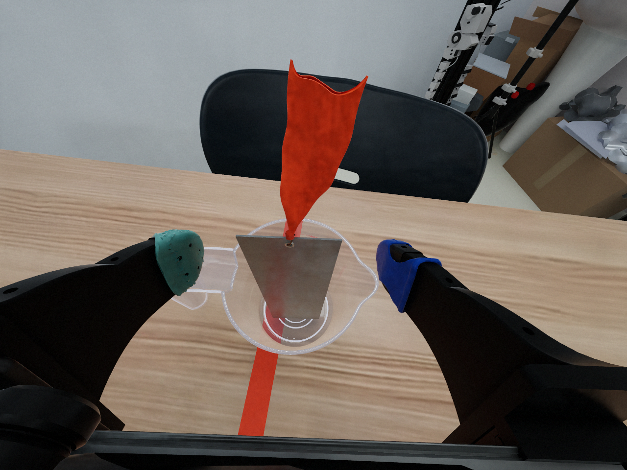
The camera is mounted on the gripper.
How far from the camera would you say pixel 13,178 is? Approximately 296 millimeters.
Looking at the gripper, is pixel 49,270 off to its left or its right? Left, judging by the image.
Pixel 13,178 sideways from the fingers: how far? That's 374 millimeters to the left.
